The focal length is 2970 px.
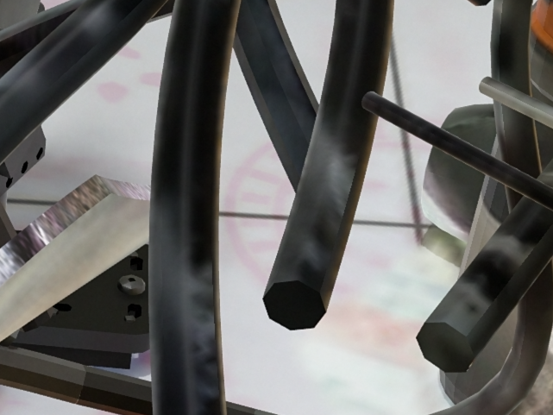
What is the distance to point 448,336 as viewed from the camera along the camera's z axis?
0.357m

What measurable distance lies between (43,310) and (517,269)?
0.215 metres

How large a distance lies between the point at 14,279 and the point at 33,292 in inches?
2.73

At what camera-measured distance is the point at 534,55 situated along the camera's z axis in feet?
3.917

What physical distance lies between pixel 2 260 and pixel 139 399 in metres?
0.170

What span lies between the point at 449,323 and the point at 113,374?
0.802ft

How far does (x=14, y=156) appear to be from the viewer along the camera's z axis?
1.210 metres

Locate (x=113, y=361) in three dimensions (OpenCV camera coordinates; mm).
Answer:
(-70, 67, 1280)

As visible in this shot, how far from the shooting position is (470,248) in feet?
4.131

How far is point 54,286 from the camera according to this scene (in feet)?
1.741

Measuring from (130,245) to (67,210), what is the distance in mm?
97

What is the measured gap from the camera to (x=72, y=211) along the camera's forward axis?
46.2 centimetres

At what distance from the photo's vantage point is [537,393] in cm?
126.0

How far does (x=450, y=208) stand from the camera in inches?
53.71

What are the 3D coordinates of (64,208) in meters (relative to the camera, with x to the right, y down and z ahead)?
(-0.033, 0.000, 0.460)

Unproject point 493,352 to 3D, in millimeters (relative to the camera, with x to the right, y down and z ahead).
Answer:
(91, 61, 1257)

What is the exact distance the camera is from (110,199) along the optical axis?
0.492 meters
